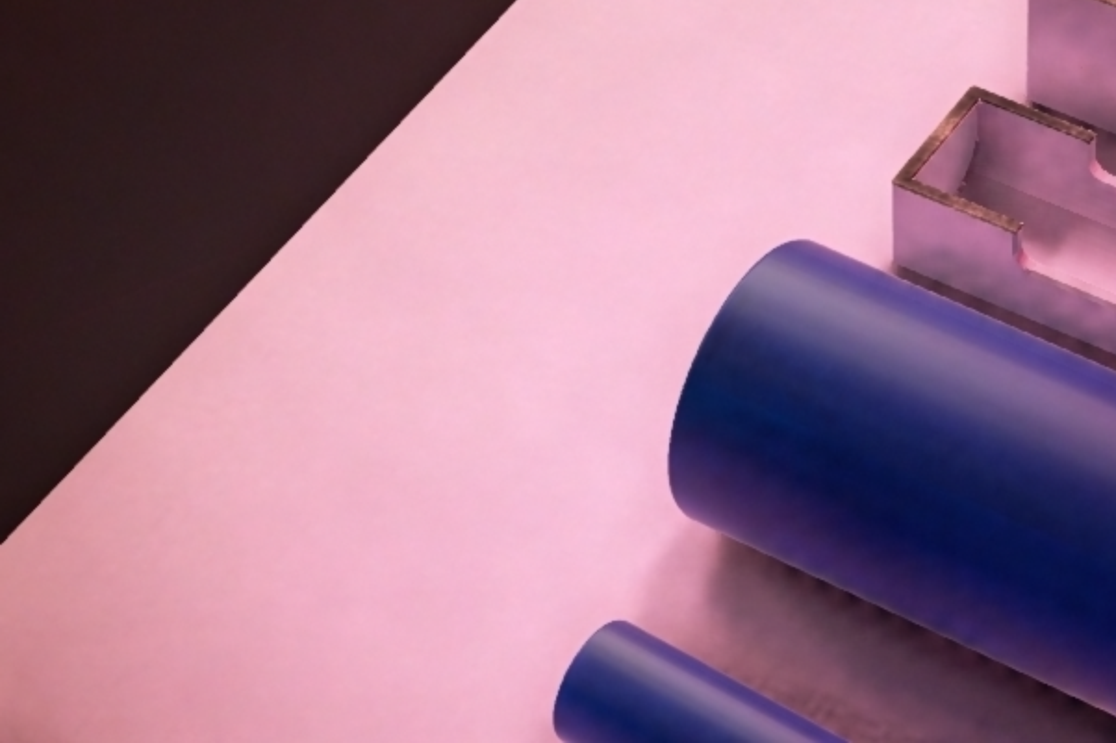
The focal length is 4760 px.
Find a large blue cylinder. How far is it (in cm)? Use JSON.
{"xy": [925, 484], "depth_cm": 48.9}
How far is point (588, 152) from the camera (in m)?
0.564
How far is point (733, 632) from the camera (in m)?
0.512
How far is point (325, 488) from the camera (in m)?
0.529
